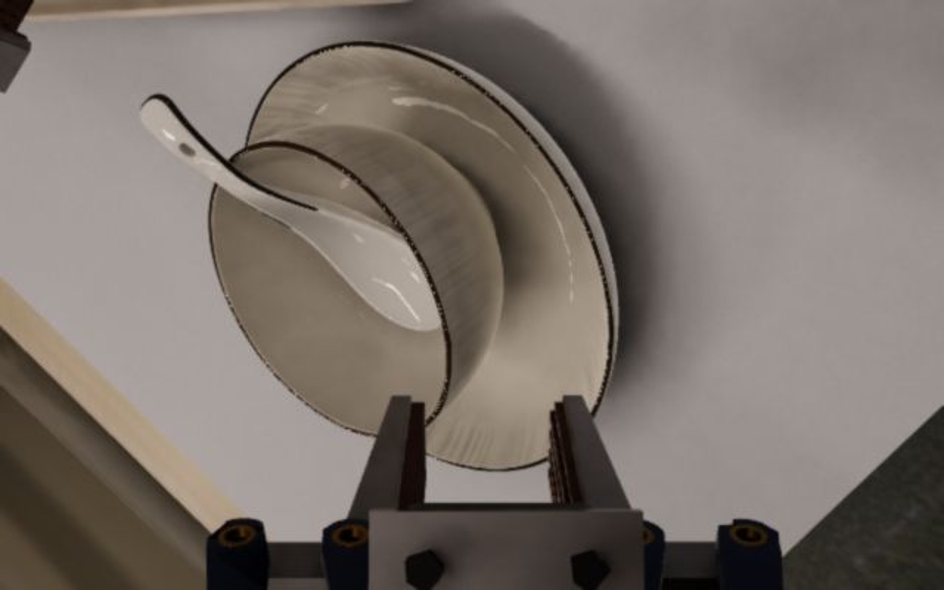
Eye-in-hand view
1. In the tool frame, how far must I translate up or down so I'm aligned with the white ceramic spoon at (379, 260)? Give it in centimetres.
1.3 cm down
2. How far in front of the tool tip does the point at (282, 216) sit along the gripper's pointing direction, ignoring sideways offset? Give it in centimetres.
15.2 cm
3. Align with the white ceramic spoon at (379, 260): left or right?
left
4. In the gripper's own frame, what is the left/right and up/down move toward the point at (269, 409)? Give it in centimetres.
11.7 cm left / 14.2 cm down
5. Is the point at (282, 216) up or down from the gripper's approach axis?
up
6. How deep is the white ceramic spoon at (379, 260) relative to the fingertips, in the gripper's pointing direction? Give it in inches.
6.8 in
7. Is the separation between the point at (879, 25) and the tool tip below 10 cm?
no
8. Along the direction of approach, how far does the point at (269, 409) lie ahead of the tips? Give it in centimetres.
30.1 cm
